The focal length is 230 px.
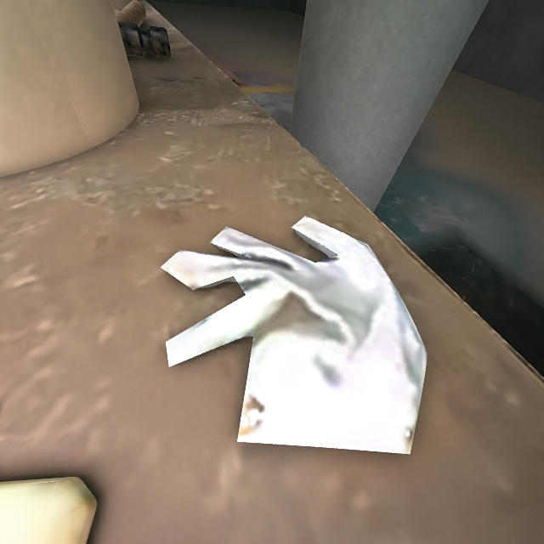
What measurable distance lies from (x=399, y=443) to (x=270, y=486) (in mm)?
41

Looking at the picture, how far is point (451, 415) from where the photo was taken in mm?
84

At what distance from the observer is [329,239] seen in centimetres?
11.9

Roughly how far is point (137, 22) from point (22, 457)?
55.7 cm

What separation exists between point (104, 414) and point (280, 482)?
60 millimetres

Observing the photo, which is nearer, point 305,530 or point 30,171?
point 305,530

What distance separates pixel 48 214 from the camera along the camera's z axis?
126mm

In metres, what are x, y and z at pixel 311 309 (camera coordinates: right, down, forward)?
(0.015, 0.014, 0.087)

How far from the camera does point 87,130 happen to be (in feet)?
0.53

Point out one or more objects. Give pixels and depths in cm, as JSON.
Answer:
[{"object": "white glove", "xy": [355, 370], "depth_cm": 7.7}]

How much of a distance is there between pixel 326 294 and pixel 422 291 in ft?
0.20

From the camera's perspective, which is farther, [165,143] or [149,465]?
[165,143]

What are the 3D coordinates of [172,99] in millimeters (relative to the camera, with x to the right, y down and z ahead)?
(-103, -179, 239)

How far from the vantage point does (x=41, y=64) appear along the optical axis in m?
0.13

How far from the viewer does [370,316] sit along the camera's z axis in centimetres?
8.8

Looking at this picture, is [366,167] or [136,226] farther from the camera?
[366,167]

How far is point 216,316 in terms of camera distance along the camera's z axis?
0.09 meters

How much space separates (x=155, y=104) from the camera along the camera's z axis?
227 millimetres
